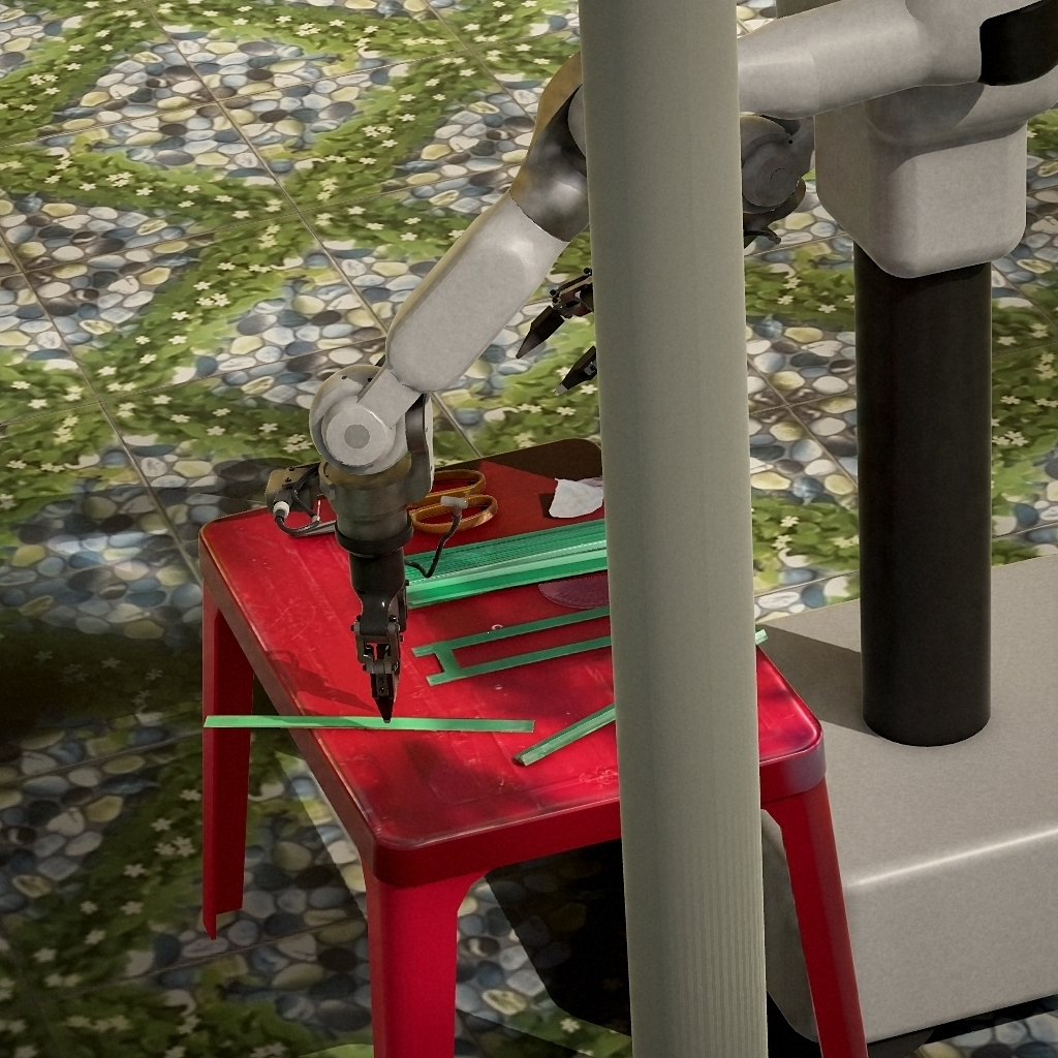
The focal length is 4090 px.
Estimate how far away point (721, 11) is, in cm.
221.2
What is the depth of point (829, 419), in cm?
517.7
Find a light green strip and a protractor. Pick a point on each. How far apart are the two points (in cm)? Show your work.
Light green strip: pixel (440, 724), depth: about 373.8 cm
Protractor: pixel (586, 589), depth: about 392.7 cm
Difference in the image plane: about 18.2 cm
Depth difference = 392.7 - 373.8 = 18.9 cm
Straight-line distance = sqrt(difference in the image plane^2 + depth difference^2) = sqrt(18.2^2 + 18.9^2) = 26.2 cm
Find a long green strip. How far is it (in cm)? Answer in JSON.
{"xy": [426, 595], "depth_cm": 393.0}
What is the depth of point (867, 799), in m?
4.004
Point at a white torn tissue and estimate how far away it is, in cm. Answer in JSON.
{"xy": [590, 495], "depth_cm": 406.8}
